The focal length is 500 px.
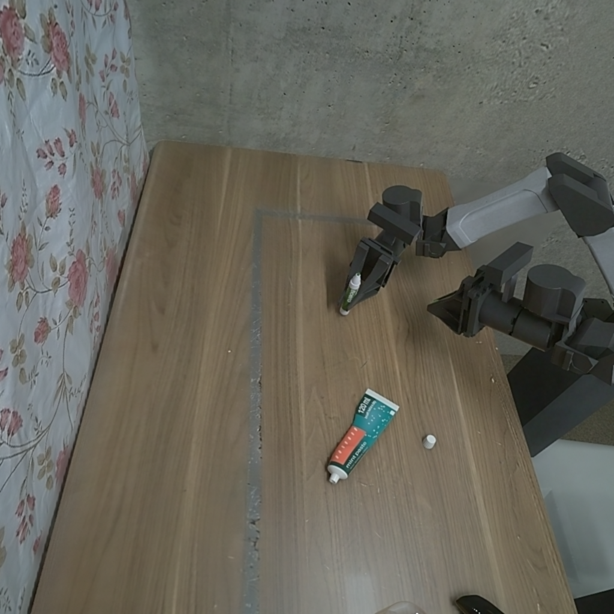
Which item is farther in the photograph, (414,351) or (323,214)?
(323,214)

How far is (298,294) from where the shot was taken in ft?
3.23

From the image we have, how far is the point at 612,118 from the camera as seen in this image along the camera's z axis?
1.20m

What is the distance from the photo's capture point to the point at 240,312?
93.9cm

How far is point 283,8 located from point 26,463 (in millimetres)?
917

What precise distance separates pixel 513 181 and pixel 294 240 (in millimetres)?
671

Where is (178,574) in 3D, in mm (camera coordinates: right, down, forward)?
(-170, 354, 667)

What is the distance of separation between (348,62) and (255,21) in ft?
0.69

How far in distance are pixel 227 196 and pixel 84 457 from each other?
0.63 metres

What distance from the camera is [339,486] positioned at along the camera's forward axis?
0.77m

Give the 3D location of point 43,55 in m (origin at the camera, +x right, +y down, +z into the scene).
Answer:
(-0.321, -0.307, 0.614)

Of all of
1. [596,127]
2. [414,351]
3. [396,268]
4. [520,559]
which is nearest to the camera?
[520,559]

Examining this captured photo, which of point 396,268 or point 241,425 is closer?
point 241,425

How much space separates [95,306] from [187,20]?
60.8 centimetres

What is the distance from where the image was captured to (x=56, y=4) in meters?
0.64

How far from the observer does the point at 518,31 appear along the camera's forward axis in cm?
103.6

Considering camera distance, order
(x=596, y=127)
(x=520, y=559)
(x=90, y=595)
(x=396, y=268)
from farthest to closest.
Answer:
1. (x=596, y=127)
2. (x=396, y=268)
3. (x=520, y=559)
4. (x=90, y=595)

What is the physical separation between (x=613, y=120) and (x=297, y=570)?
1214 millimetres

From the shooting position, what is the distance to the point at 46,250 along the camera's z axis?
66.1 centimetres

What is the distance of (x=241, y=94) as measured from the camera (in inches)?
44.86

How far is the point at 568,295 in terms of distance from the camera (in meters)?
0.65

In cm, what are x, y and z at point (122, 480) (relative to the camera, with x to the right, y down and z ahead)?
(-26.6, 25.1, 72.8)

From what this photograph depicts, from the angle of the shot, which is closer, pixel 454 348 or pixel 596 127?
pixel 454 348
